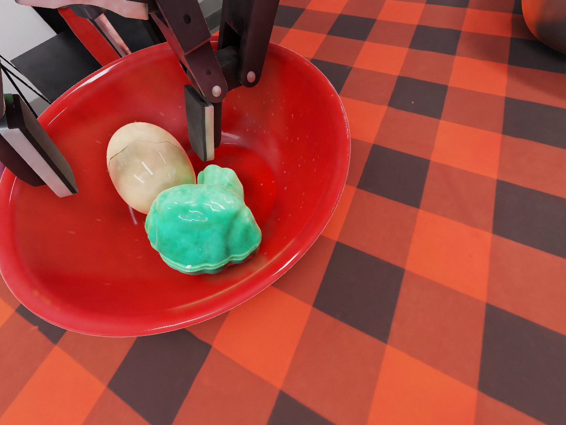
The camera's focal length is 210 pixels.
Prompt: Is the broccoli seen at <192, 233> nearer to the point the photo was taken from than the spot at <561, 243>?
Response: Yes.

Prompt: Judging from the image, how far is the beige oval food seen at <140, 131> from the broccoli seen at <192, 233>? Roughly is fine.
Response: ~7 centimeters.

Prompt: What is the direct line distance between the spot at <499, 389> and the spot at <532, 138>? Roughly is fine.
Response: ~16 centimeters.

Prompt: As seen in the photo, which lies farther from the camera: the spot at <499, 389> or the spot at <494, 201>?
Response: The spot at <494, 201>.

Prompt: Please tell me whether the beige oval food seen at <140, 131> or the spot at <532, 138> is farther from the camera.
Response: The spot at <532, 138>.

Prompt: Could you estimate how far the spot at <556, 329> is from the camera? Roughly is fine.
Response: ~10 centimeters.

